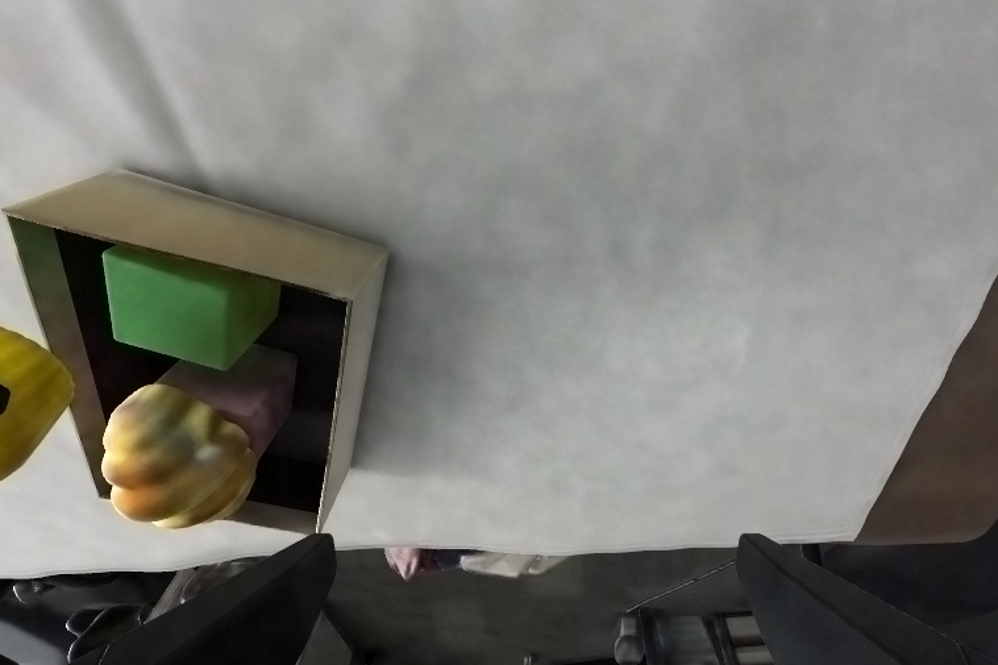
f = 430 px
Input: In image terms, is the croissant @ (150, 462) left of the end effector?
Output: yes
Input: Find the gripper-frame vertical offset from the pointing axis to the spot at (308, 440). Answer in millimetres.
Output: 135 millimetres down
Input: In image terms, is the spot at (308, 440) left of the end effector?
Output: yes
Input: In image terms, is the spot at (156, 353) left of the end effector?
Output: yes
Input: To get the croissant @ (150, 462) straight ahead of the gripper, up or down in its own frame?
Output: down
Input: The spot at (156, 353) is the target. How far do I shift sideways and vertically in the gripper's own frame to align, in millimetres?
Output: 287 millimetres to the left / 44 millimetres down
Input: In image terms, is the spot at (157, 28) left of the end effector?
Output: yes
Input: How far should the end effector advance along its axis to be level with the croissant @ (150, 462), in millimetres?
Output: 128 millimetres
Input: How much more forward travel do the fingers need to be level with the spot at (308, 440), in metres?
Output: 0.26 metres
